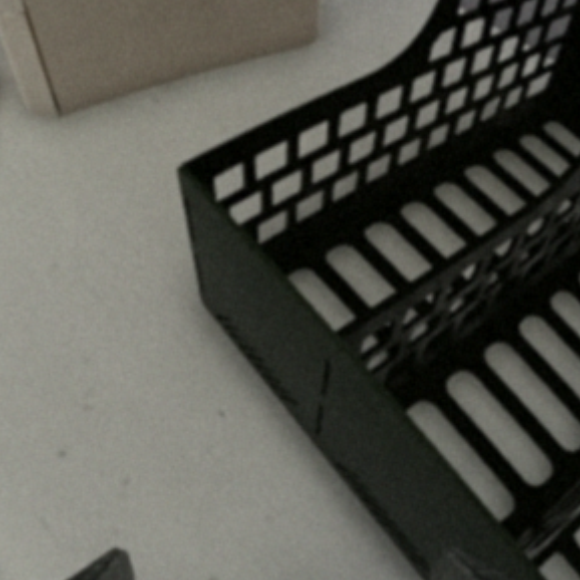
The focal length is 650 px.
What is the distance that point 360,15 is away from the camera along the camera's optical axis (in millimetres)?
426

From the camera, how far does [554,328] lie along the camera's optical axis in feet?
0.931

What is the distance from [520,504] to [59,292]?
228mm

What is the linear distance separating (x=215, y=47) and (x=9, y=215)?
0.158 m

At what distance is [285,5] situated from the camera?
1.210 ft

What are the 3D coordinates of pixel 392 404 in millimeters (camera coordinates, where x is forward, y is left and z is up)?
(171, -28, -30)

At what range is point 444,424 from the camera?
0.862 feet

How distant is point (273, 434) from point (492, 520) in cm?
12.2

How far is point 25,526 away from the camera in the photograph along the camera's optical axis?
0.234 meters

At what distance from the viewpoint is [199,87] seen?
0.378 metres

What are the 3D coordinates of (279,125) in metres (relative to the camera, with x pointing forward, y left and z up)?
(0.233, 0.003, 0.060)

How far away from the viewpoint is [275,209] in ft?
0.891

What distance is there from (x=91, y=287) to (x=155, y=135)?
105mm

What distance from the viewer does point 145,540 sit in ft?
0.767

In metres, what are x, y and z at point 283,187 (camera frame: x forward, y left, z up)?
(0.333, 0.003, 0.053)

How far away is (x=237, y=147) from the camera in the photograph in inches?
8.92
